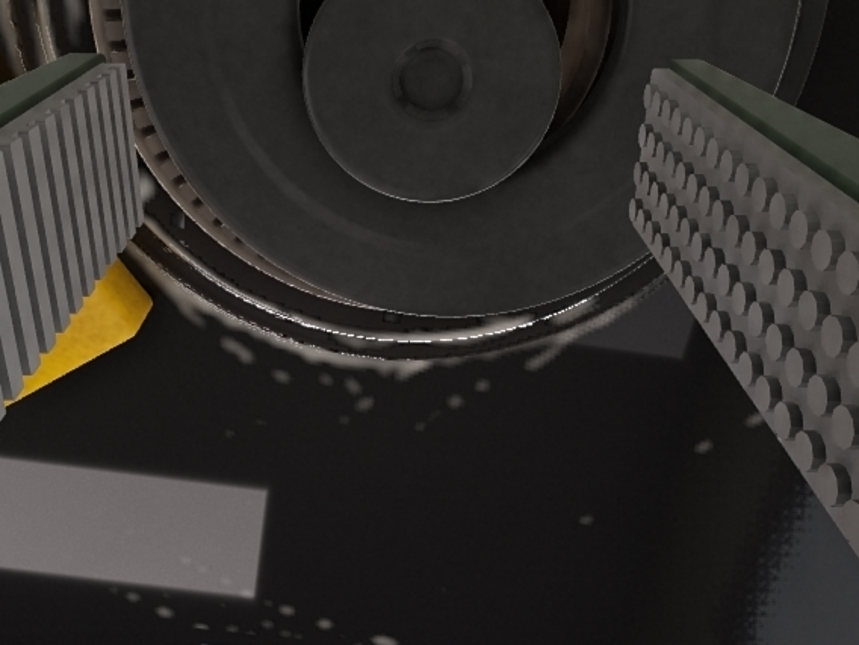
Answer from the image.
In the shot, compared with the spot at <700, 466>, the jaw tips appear higher.
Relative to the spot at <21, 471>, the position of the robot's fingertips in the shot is higher.
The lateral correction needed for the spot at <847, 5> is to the right.
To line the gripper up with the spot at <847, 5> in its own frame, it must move 0.4 centimetres up.
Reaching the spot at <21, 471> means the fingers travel 11.2 centimetres left, 13.1 centimetres down and 9.5 centimetres forward.
